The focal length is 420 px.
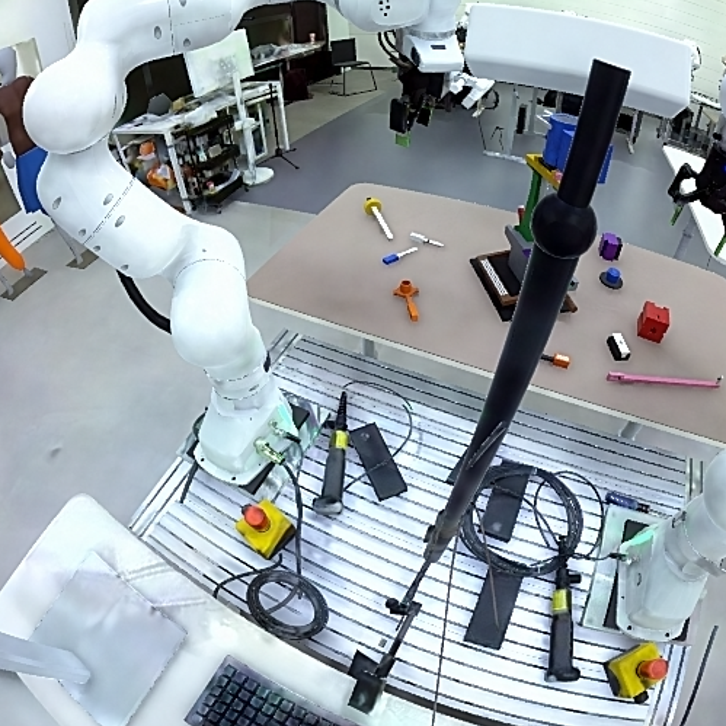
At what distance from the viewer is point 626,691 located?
0.424m

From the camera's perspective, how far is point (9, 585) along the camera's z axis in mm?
538

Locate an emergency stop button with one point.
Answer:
(635, 674)

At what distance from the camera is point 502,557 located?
0.628m

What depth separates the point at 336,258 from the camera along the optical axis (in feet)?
3.230

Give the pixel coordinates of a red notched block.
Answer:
(648,317)

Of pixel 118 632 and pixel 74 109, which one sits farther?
pixel 118 632

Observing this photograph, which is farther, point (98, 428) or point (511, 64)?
point (98, 428)

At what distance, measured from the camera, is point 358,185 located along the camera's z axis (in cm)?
124.2

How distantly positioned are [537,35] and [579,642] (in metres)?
0.780

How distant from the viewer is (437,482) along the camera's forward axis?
0.762m

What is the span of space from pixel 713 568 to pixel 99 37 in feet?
3.339

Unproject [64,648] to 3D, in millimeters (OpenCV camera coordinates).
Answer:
(-490, 487, 473)

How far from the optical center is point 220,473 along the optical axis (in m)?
0.750

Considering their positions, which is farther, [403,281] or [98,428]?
[98,428]

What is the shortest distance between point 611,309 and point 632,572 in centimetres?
55.2

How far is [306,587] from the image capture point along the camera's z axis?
607 millimetres

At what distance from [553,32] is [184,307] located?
0.488 meters

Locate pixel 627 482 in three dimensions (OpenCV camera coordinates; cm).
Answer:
(52.5, 24.9, 71.4)
